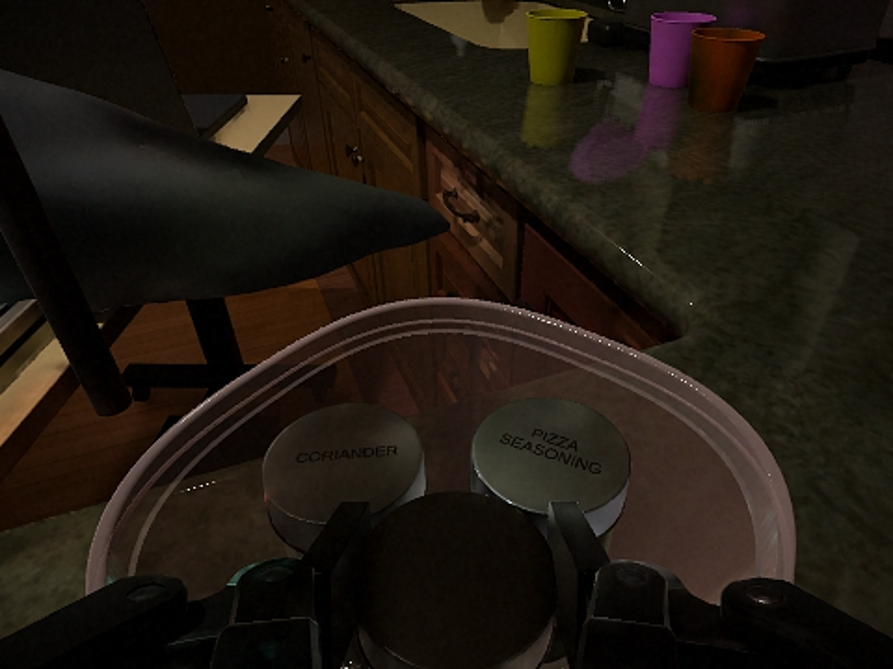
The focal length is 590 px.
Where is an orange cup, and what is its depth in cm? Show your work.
Pixel: (709, 84)
Opposite edges: (720, 112), (729, 27)
Size in pixels = √((729 - 720)² + (112 - 27)²) = 85 px
Actual size ≈ 10.7 cm
Distance = focal length · actual size / size in pixels = 590 · 10.7 / 85 = 74.3 cm
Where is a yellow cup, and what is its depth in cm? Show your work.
Pixel: (557, 58)
Opposite edges: (557, 9), (557, 85)
Size in pixels = 85 - 9 = 76 px
Actual size ≈ 11.1 cm
Distance = focal length · actual size / size in pixels = 590 · 11.1 / 76 = 86.2 cm
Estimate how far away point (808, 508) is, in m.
0.26
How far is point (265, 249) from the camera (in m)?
0.60
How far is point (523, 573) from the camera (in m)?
0.13
